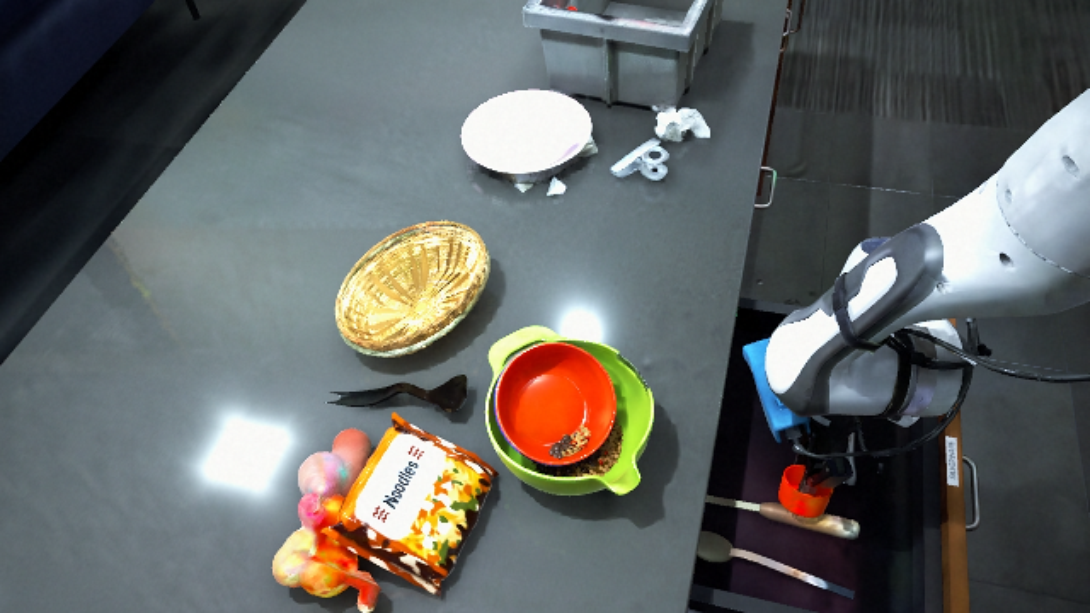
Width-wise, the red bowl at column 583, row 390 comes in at 5.4 inches.
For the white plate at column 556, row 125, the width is 8.2 inches.
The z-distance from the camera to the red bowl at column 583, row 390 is 38.9 inches.
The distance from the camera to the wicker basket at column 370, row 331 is 43.5 inches.
